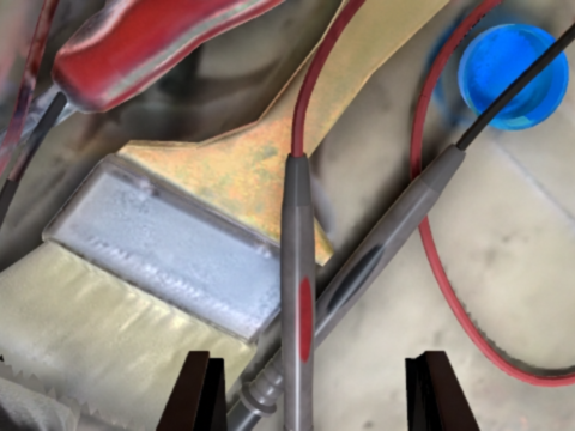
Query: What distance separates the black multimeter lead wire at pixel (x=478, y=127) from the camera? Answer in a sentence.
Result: Its depth is about 0.239 m.
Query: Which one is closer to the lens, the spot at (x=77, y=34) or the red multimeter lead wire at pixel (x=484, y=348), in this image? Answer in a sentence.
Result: I'd say the spot at (x=77, y=34).
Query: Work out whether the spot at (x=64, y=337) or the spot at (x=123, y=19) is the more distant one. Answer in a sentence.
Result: I'd go with the spot at (x=64, y=337).
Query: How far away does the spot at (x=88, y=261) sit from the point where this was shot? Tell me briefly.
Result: 0.252 m.
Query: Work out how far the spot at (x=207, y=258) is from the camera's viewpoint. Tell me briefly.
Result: Depth: 0.251 m.
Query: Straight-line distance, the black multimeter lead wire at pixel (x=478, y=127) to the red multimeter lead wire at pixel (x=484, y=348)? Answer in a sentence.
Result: I get 0.076 m.
